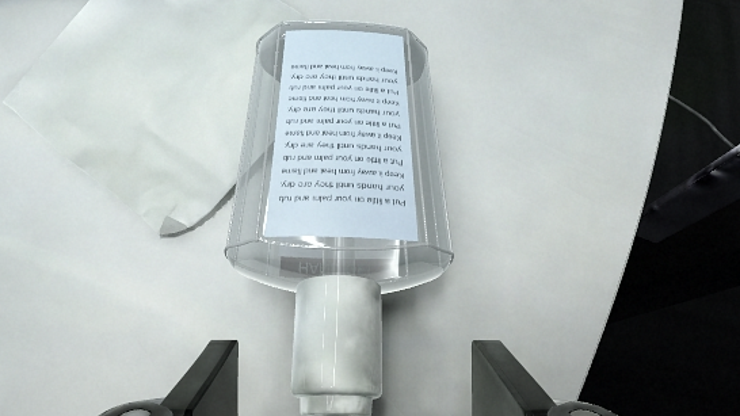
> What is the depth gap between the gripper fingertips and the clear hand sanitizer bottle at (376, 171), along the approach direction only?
3.3 centimetres along the approach axis.
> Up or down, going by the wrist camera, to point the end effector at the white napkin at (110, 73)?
Up from the camera's view.
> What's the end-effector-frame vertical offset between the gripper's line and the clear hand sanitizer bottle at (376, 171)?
Shift 5.1 centimetres up to line up.
